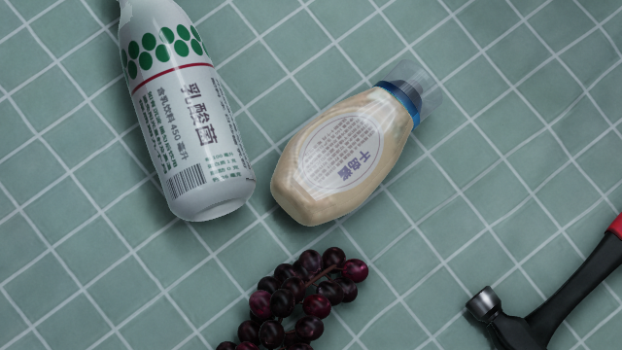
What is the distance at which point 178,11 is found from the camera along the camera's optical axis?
1.413 meters

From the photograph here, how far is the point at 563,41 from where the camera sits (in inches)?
60.30

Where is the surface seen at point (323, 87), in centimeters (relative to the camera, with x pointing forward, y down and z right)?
(147.8, -7.0, 1.0)

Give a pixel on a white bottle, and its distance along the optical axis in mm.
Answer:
[162,29], 1395 mm

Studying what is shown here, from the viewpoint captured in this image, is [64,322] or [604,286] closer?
[64,322]

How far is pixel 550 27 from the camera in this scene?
5.032ft

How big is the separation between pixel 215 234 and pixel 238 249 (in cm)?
2.1

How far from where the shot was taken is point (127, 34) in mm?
1404

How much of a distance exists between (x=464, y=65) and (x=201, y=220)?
0.263 metres

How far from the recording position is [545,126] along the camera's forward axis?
1.503 meters

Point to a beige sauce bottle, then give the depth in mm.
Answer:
[307, 171], 1405 mm

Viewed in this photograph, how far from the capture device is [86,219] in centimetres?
140.3

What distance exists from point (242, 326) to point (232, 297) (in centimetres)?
3.1

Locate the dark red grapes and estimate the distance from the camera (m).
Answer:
(292,283), 1.390 m

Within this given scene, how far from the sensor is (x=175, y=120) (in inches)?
54.09

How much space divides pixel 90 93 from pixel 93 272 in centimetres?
14.3

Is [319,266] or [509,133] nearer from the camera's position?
[319,266]

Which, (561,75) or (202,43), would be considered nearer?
(202,43)

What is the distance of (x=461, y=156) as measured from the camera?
148.2cm

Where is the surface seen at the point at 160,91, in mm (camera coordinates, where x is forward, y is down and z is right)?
(1381, -62, -112)
